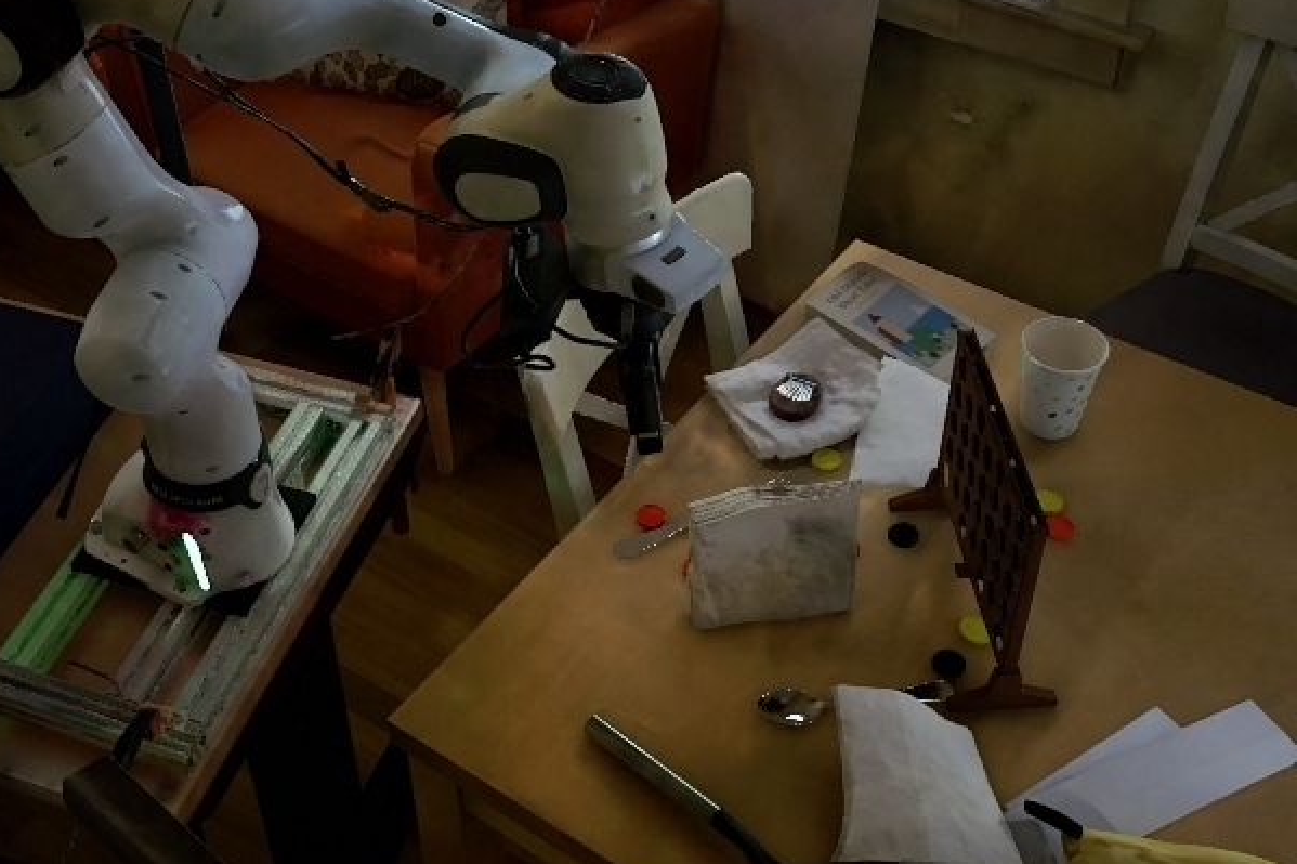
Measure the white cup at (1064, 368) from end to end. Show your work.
Physical size ≈ 12.9 cm
Endpoints: (1064, 318), (1064, 437)
Apparent size = 437 - 318 = 119 px
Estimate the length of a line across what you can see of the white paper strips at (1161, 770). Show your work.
Physical size ≈ 7.3 cm
Endpoints: (1149, 743), (1182, 816)
Apparent size = sqrt((1182 - 1149)^2 + (816 - 743)^2) = 80 px
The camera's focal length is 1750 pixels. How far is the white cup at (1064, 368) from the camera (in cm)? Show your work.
Distance = focal length * physical size / apparent size = 1750 * 12.9 / 119 = 189.7 cm
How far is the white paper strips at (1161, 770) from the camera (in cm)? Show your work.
Distance = focal length * physical size / apparent size = 1750 * 7.3 / 80 = 159.7 cm
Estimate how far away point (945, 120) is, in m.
2.89
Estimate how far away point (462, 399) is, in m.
3.10
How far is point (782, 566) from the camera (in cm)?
168.2
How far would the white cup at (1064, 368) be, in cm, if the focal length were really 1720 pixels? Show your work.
Distance = focal length * physical size / apparent size = 1720 * 12.9 / 119 = 186.5 cm
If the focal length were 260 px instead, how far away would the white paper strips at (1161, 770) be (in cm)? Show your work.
Distance = focal length * physical size / apparent size = 260 * 7.3 / 80 = 23.7 cm
